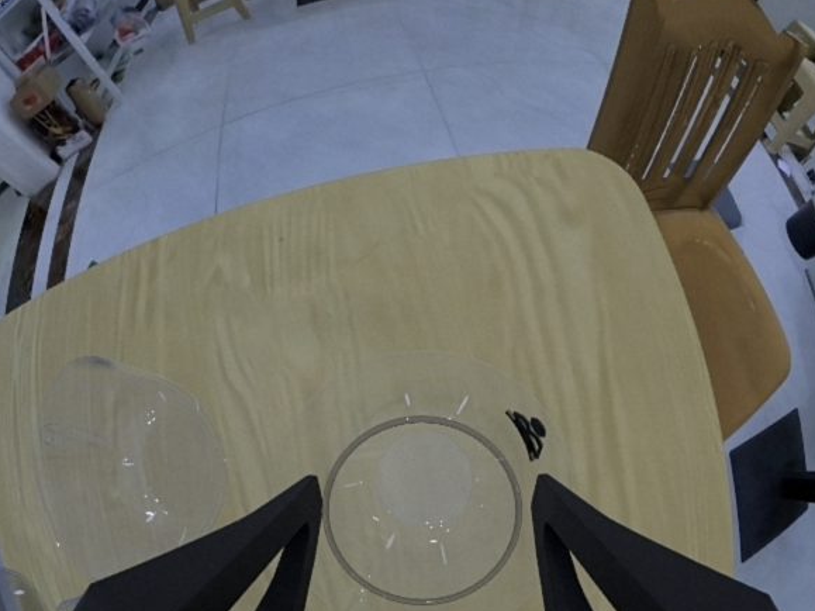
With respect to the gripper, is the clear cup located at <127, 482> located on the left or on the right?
Hmm, left.
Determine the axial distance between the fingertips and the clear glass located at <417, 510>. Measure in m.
0.036 meters ahead.
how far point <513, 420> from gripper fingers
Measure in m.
Looks like 0.056 meters.
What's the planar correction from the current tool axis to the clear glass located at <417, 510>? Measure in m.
Move 0.005 meters left and 0.046 meters down.
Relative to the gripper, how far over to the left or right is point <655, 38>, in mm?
Looks like 221 millimeters right.
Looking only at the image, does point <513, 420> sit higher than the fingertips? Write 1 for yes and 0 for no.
1.
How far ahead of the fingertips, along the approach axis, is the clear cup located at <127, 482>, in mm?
That'd be 35 millimeters.
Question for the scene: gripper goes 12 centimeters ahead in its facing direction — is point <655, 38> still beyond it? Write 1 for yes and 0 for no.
1
